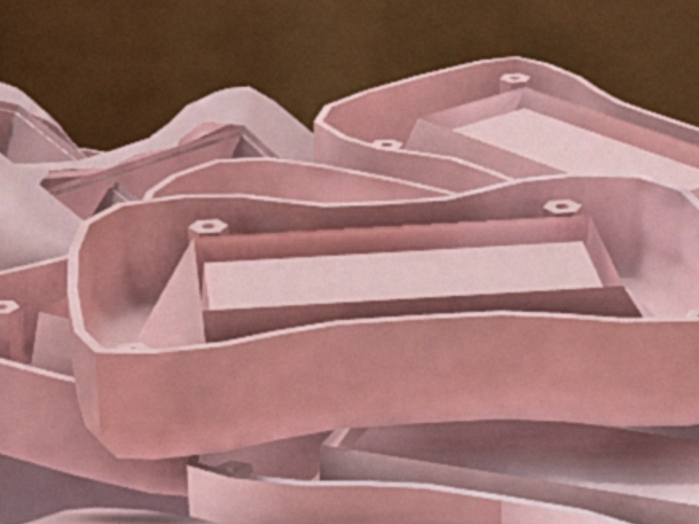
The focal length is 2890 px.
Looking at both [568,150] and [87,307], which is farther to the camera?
[568,150]

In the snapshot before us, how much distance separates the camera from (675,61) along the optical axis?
0.51 metres

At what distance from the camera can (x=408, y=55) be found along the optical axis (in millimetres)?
560

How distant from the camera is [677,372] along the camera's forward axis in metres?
0.35

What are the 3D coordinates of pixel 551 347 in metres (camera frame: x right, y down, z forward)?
(0.025, 0.011, 0.353)

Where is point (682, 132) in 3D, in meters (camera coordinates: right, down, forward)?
(0.054, -0.021, 0.468)

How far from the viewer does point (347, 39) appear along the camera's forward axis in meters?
0.57

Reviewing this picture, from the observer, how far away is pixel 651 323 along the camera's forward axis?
1.148 feet

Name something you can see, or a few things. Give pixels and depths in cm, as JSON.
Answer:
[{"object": "pink case", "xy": [286, 286], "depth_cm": 37.1}]

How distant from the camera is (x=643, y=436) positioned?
36.7 cm

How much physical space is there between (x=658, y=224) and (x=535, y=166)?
0.06m

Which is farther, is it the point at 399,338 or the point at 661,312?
the point at 661,312

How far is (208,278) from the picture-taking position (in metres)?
0.37

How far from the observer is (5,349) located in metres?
0.41

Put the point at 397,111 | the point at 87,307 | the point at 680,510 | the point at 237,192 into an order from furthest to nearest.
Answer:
1. the point at 397,111
2. the point at 237,192
3. the point at 87,307
4. the point at 680,510

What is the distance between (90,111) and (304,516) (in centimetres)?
25.9

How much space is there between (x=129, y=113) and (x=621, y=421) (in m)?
0.26
